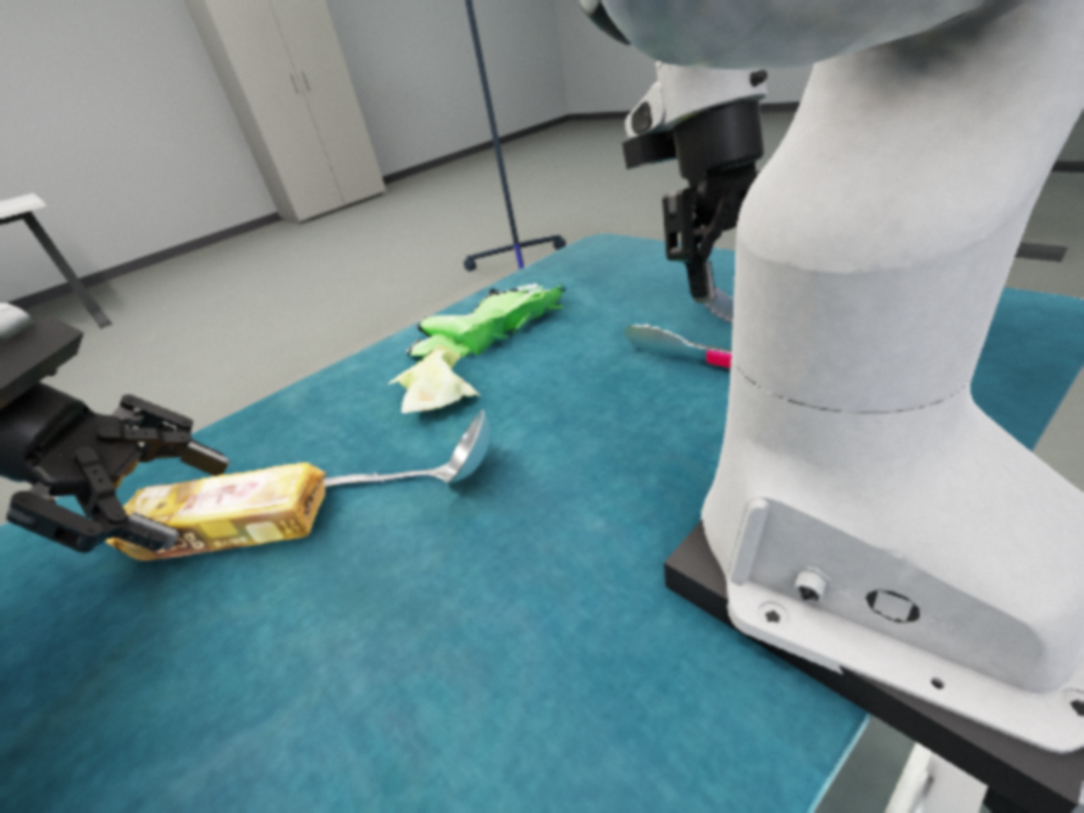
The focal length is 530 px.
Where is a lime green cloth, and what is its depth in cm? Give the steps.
Position in the image: (502, 315)
Endpoints: (406, 355), (565, 286)
Size in pixels = √((565 - 406)² + (355 - 286)²) = 173 px
True size ≈ 24.1 cm
Distance from the camera = focal length × true size / size in pixels = 530 × 24.1 / 173 = 73.8 cm
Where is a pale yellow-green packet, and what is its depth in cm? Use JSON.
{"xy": [427, 383], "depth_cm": 57.9}
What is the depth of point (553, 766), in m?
0.291
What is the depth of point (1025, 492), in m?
0.249
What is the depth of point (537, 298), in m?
0.715
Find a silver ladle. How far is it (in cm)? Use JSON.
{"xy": [461, 470], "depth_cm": 45.7}
